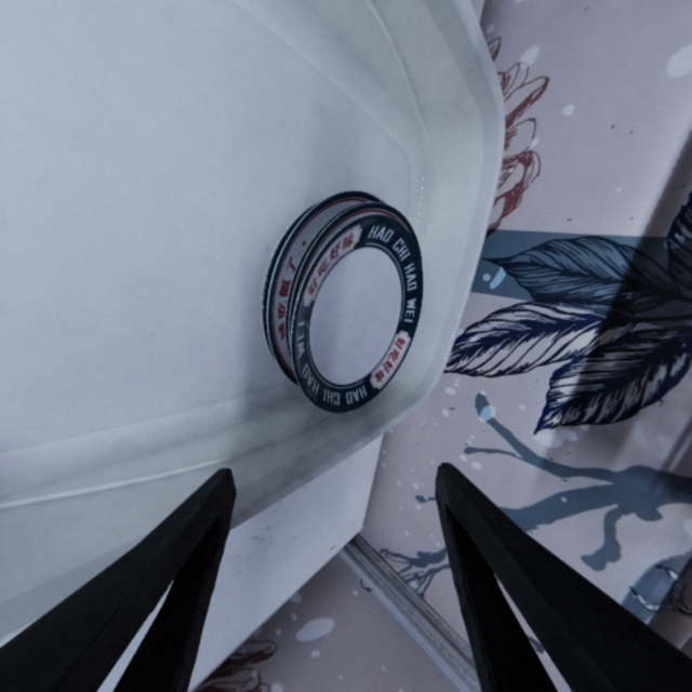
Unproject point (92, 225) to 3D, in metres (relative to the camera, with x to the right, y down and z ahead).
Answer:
(-0.133, -0.063, 0.140)

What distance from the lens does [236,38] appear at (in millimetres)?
158

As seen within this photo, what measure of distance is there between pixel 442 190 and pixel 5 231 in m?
0.356

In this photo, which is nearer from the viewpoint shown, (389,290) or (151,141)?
(151,141)

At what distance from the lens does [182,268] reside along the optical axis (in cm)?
17.5

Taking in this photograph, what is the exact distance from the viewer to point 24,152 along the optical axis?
11.8 centimetres

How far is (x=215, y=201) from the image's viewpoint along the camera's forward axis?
177mm

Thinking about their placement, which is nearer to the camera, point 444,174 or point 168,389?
point 168,389

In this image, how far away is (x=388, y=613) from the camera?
1.607 ft

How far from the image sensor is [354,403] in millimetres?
267

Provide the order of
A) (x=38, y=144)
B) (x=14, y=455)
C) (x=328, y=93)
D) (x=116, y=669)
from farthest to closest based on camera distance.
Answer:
(x=116, y=669) > (x=328, y=93) > (x=14, y=455) > (x=38, y=144)

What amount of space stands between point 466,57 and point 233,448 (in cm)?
33.7

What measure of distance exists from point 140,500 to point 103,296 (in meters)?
0.119

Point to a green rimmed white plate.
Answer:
(361, 333)

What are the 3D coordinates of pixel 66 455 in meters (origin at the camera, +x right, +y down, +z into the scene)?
(-0.168, 0.066, 0.160)

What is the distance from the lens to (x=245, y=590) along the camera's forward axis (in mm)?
342

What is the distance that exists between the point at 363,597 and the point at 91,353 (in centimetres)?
61.8

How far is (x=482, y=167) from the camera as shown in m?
0.283
